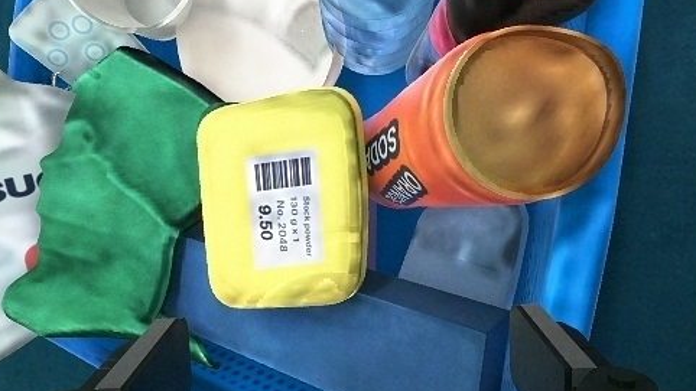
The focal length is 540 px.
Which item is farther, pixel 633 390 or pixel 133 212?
pixel 133 212

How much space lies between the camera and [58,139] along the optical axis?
1.100 ft

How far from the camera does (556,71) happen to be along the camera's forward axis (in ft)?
0.509

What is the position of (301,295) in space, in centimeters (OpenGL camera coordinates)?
(-2.1, -4.4, -24.2)

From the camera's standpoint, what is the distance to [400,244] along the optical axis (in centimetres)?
30.4

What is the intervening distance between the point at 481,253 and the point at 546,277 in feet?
0.200

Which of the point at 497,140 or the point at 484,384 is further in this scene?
the point at 484,384

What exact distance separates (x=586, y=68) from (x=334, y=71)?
5.70 inches

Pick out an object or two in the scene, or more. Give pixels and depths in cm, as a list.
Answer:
- yellow box (263,192): 23.8 cm
- green cloth (126,130): 32.5 cm
- orange can (560,114): 15.5 cm

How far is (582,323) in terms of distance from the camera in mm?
184

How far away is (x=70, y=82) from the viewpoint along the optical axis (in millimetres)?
352

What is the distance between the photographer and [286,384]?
0.954 feet

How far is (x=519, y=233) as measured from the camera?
0.247 m

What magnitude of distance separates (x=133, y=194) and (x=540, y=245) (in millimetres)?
215

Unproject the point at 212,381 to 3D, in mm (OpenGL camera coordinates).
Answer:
(-71, -98, -293)

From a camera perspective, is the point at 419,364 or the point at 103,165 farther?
the point at 103,165

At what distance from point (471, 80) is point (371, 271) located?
0.148 meters

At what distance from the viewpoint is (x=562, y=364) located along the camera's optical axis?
109 mm
